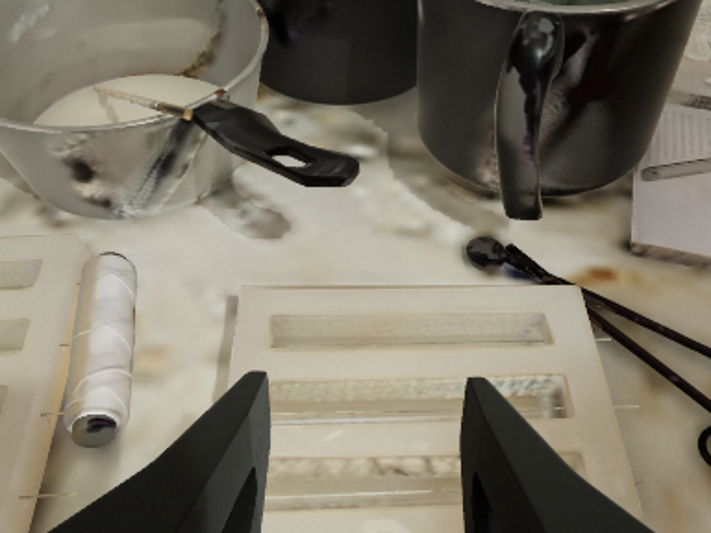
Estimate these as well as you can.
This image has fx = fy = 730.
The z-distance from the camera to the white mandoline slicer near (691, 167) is 46.7 cm.
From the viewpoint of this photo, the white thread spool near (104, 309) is 36.0 cm away.
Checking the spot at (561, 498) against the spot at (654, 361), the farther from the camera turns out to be the spot at (654, 361).
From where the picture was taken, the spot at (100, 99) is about 51.8 cm away.
